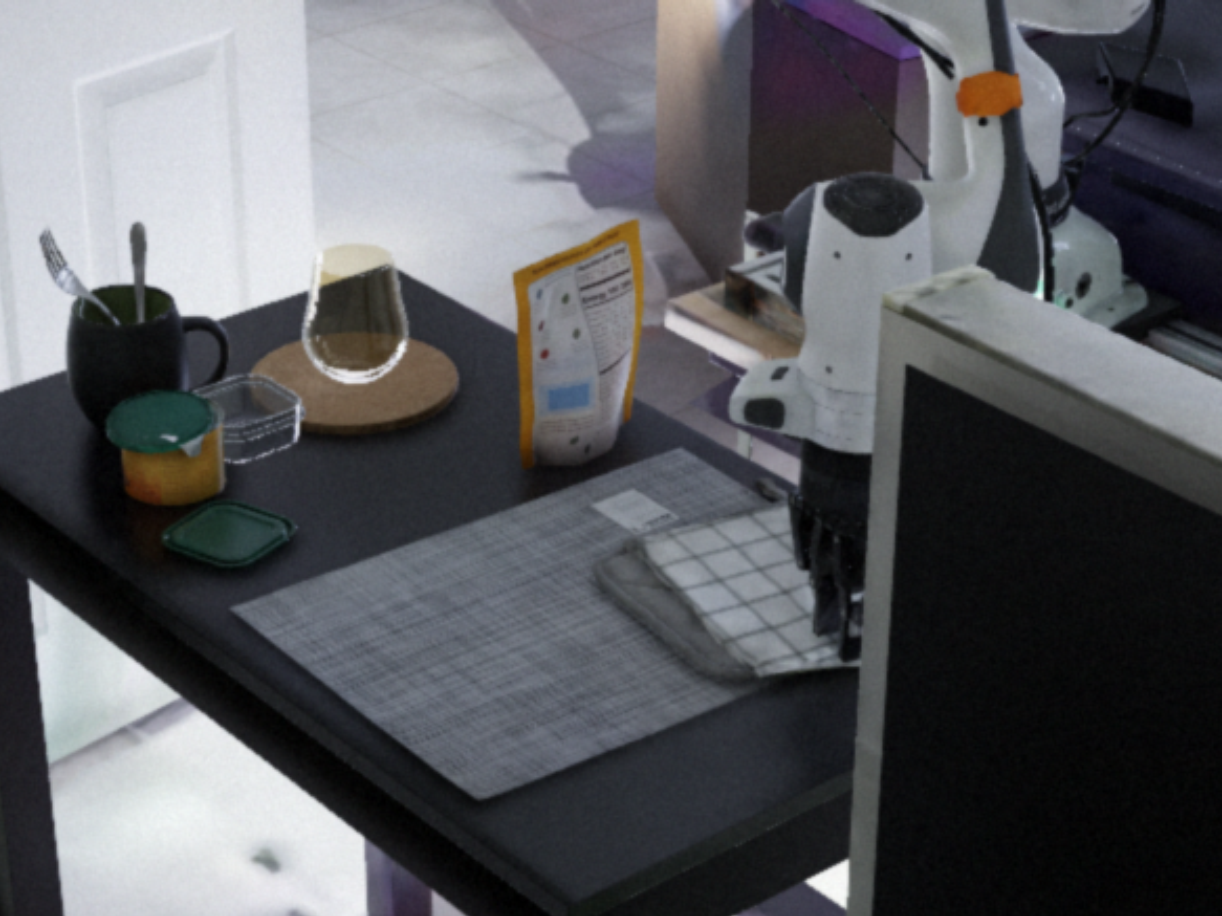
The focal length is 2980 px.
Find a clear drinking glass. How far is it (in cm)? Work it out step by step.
Location: (367, 300)
Endpoints: (355, 243), (355, 383)
Size in pixels = 383 - 243 = 140 px
Real size: about 12.3 cm
Depth = focal length * real size / size in pixels = 2980 * 12.3 / 140 = 261.8 cm
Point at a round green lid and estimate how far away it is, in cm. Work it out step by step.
Location: (191, 418)
Endpoints: (107, 421), (213, 421)
Size in pixels = 213 - 107 = 106 px
Real size: about 8.9 cm
Depth = focal length * real size / size in pixels = 2980 * 8.9 / 106 = 250.2 cm
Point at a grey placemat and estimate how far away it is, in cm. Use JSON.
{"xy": [512, 701], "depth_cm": 216.8}
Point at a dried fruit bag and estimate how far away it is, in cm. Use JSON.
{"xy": [596, 365], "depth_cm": 243.8}
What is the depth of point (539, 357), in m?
2.410
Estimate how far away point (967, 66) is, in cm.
209.2
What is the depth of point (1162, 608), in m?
1.609
